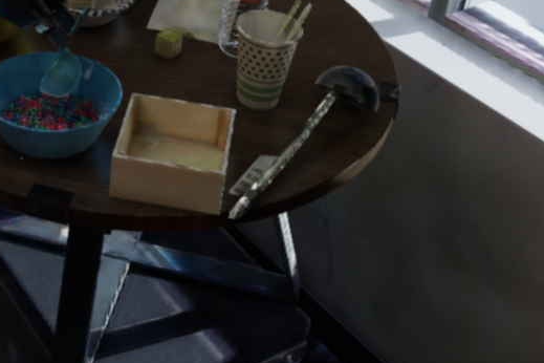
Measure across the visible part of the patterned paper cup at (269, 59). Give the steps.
Real size ≈ 13.3 cm
Edges: (269, 10), (269, 108)
Size in the image = 108 − 10 = 98 px
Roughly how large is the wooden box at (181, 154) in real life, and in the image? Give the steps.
Real size ≈ 13.1 cm
Edges: (115, 143), (227, 162)
Size in the image = √((227 − 115)² + (162 − 143)²) = 114 px
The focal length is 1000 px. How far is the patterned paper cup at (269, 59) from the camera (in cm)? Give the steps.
Distance = focal length × real size / size in the image = 1000 × 13.3 / 98 = 135.7 cm
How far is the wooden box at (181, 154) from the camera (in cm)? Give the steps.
Distance = focal length × real size / size in the image = 1000 × 13.1 / 114 = 114.9 cm
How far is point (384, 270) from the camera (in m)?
2.11
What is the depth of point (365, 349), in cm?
222.9
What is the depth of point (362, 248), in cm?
215.2
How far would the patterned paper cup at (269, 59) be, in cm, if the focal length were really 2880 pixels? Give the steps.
Distance = focal length × real size / size in the image = 2880 × 13.3 / 98 = 390.9 cm
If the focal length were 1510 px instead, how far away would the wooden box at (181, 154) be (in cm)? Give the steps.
Distance = focal length × real size / size in the image = 1510 × 13.1 / 114 = 173.5 cm
